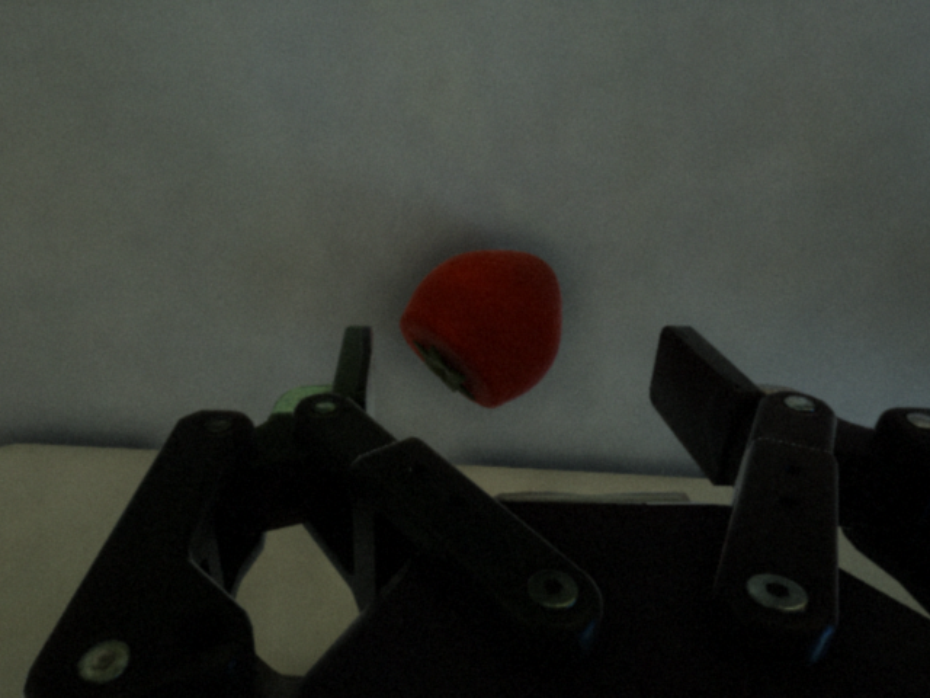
Any idea how wide the red toy strawberry is? Answer in inches. No need to be exact.
around 2 inches
